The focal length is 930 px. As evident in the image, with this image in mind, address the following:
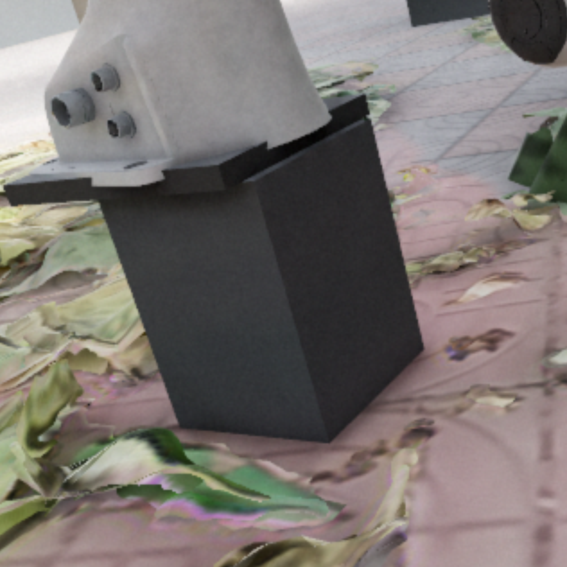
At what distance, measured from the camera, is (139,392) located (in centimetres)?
81.1

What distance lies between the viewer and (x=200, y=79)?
587 mm

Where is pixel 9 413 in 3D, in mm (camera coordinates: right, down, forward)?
(-221, 108, 794)

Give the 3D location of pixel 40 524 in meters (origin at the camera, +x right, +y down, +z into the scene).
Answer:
(-0.160, 0.162, 0.641)

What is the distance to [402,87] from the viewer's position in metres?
2.013

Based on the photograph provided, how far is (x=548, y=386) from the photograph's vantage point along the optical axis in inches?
24.44

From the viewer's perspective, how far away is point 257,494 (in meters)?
0.571

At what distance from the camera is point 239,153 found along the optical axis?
58.0 centimetres

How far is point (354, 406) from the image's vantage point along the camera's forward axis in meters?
0.652

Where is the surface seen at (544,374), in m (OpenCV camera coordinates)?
(0.185, 0.064, 0.639)

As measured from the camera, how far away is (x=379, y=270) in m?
0.678

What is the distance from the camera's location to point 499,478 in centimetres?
53.5
